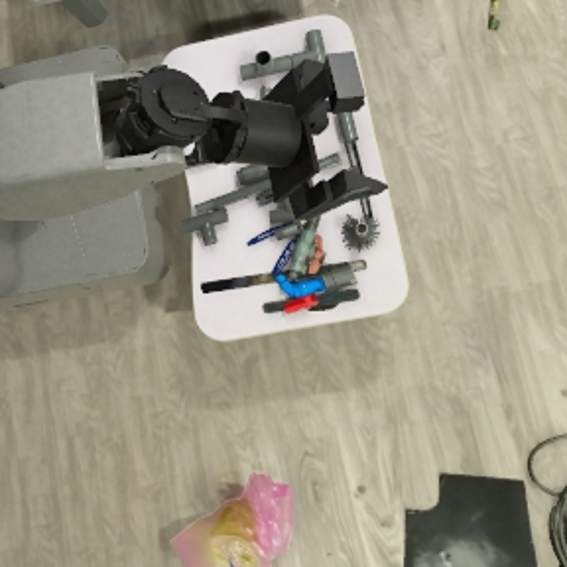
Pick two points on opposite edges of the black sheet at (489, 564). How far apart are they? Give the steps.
Actual size ≈ 25.1 cm
Edge pixels: (404, 564), (537, 564)
Size in the image = 537 - 404 = 133 px
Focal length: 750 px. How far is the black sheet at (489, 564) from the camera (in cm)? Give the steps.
Distance = focal length * actual size / size in the image = 750 * 25.1 / 133 = 141.5 cm
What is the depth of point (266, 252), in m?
1.419
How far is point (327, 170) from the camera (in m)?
1.433
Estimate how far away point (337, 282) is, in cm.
135.2
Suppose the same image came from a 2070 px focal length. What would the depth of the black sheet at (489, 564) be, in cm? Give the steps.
Distance = focal length * actual size / size in the image = 2070 * 25.1 / 133 = 390.7 cm
